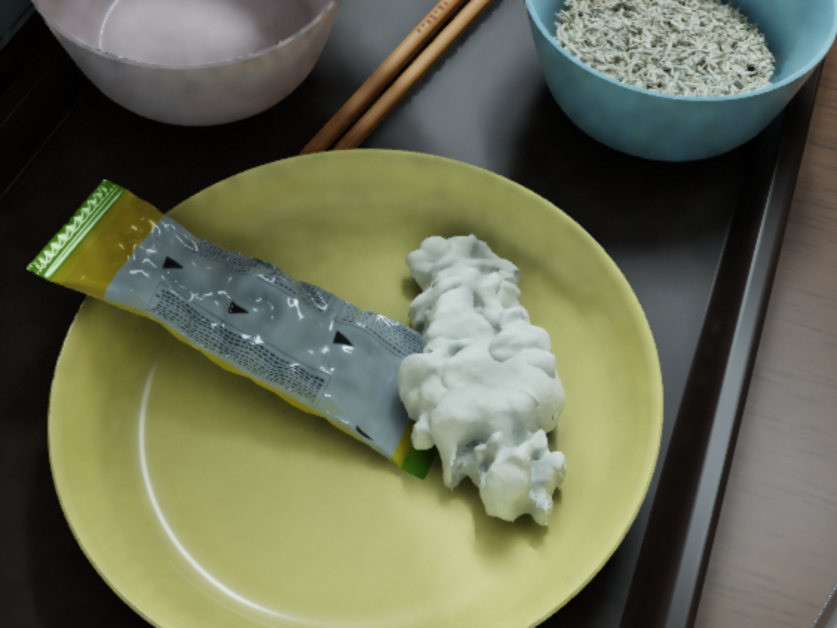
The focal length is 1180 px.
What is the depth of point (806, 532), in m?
0.37
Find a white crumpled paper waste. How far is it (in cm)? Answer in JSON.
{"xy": [474, 333], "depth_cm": 37.7}
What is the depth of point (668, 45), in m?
0.47
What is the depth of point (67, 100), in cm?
46.8
